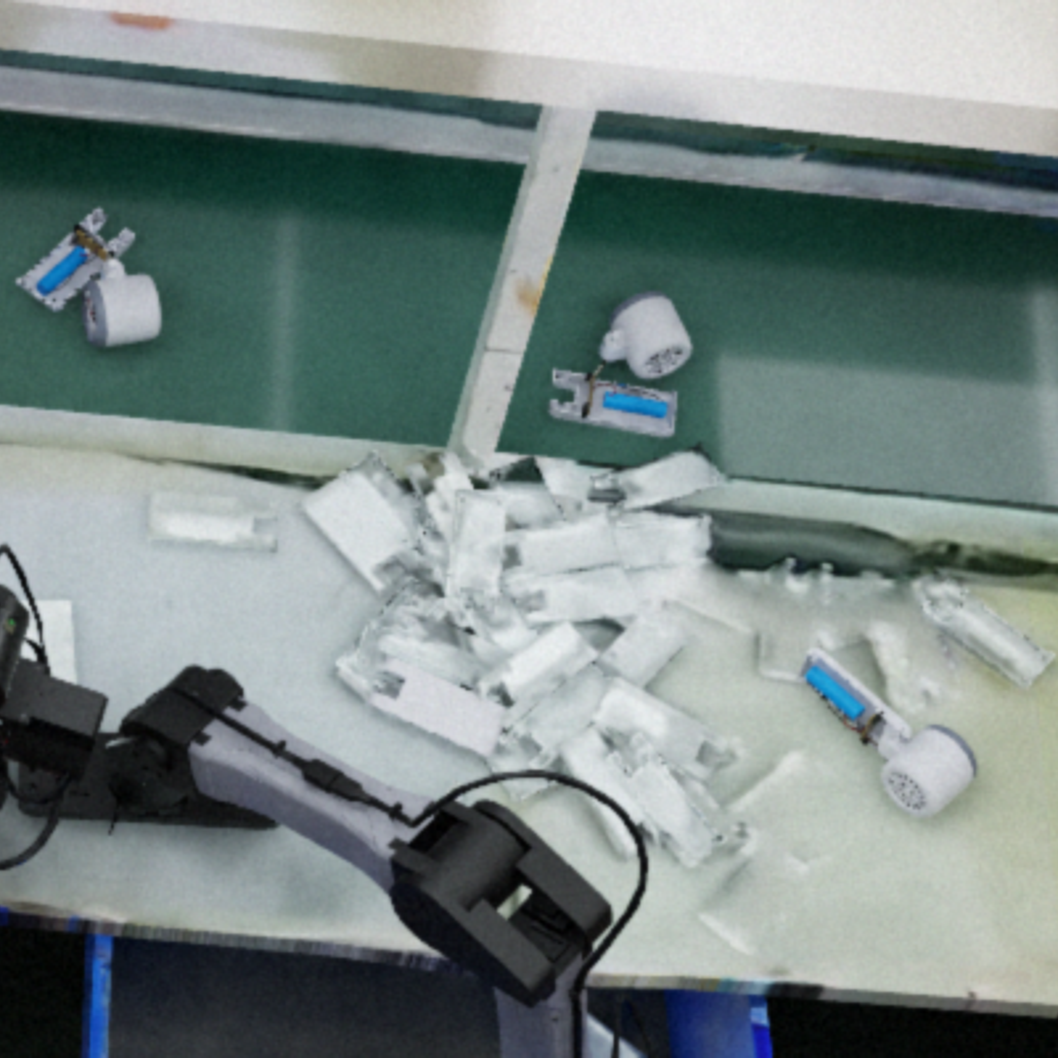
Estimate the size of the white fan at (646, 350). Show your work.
Actual span ≈ 7.2 cm
Opposite edges: (622, 301), (660, 378)
Span in pixels = sqrt((660 - 622)^2 + (378 - 301)^2) = 86 px
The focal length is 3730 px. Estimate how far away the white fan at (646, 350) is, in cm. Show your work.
Distance = focal length * actual span / span in pixels = 3730 * 7.2 / 86 = 312.3 cm
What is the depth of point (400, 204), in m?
3.175
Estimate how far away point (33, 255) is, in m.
3.102
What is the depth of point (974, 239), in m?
3.226
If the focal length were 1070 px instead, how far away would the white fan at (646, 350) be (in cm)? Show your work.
Distance = focal length * actual span / span in pixels = 1070 * 7.2 / 86 = 89.6 cm
